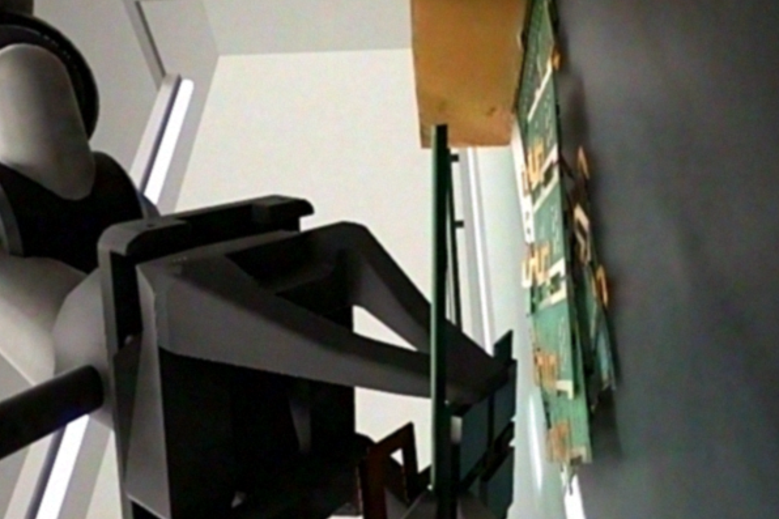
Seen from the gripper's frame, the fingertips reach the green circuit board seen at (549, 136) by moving 5.5 cm right, 5.8 cm up and 22.0 cm forward.
